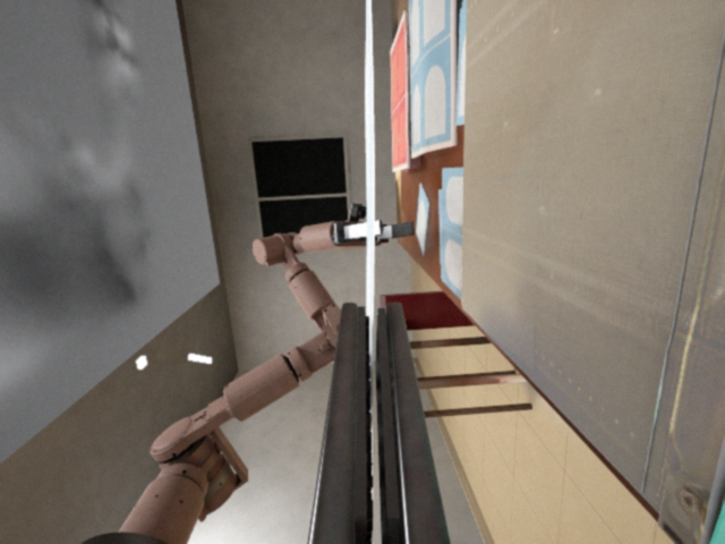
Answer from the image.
depth of the rounded blue arch card located at column 423, row 218
(Unit: cm)
79.6
From where the camera sits, does the point at column 502, row 64 lie nearer than the point at column 595, row 232?
No.
Give me the range from the camera to the point at column 401, row 135. (Unit: cm)
82.7
What depth would a depth sensor at the camera report for the point at column 604, row 30, in cm?
17.8
hey which is further back, the point at column 441, row 71 or the point at column 573, row 251
point at column 441, row 71
what depth is the point at column 425, row 99 at
(Unit: cm)
59.2
